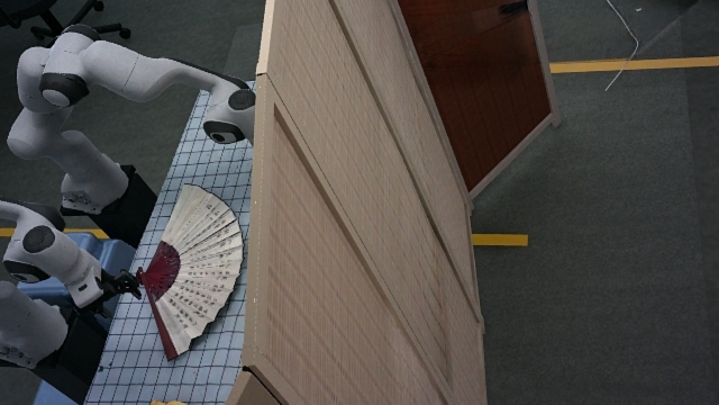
How far is the folding paper fan at (178,313) from where the picture was taken?
Answer: Its depth is about 2.25 m.
How distant is pixel (200,323) from the folding paper fan at (178,313)?
Answer: Somewhere around 0.09 m.
What's the camera depth reading for pixel (171,365)?
Answer: About 2.18 m from the camera.
depth of pixel (200,323)
Answer: About 2.19 m.
From this vantage point, how far off is pixel (184,318)?
Answer: About 2.23 m.
What's the z-distance of pixel (378,37) from the camera?
Answer: It's about 2.09 m away.
